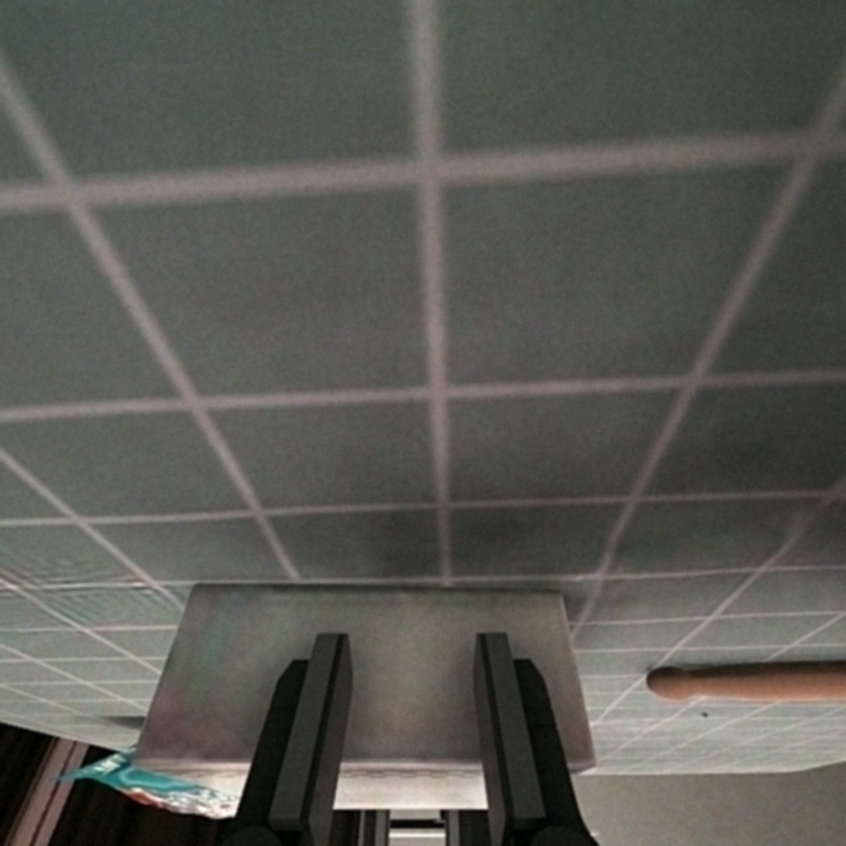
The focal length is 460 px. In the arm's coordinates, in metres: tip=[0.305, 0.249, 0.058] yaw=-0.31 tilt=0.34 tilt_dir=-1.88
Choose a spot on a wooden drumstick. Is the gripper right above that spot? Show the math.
Wooden drumstick: pixel (759, 682)
Spot straight below the gripper: (413, 551)
Gap right in the picture ≈ 0.148 m
Gap up in the picture ≈ -0.102 m
Picture right, in the arm's axes = (cos(yaw), sin(yaw)) = (cos(-0.31), sin(-0.31)) = (0.952, -0.305)
Picture up, in the arm's axes = (-sin(yaw), cos(yaw)) = (0.305, 0.952)
Move = gap right × picture right + gap up × picture up = 0.148 × (0.952, -0.305) + (-0.102) × (0.305, 0.952) = (0.110, -0.142) m
Goal = tip + move = (0.305, 0.249) + (0.110, -0.142) = (0.415, 0.107) m
Distance to move = √(0.110² + (-0.142)²) = 0.180 m
Lined up (within 0.02 m)? 0.180 ≥ 0.02, so no
